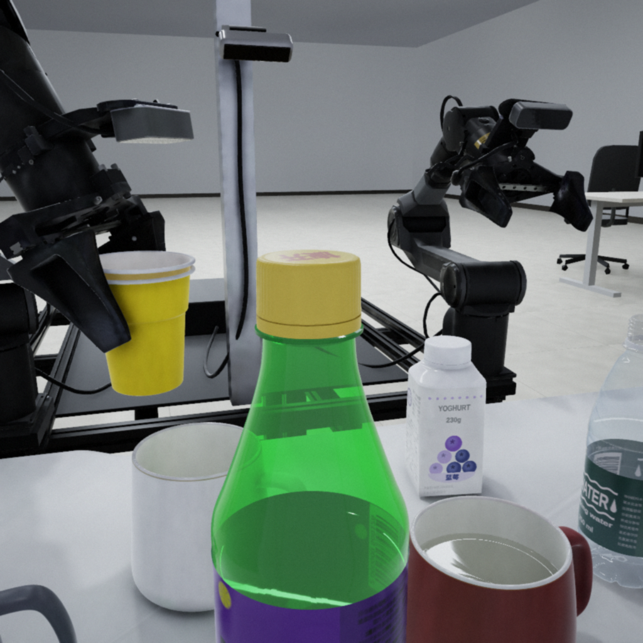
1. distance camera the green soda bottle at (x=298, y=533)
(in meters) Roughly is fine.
0.17 metres
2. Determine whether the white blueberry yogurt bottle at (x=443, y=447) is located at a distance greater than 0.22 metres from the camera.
yes
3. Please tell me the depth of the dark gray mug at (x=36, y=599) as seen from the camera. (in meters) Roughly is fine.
0.30 metres
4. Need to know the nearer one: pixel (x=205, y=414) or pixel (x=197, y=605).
pixel (x=197, y=605)
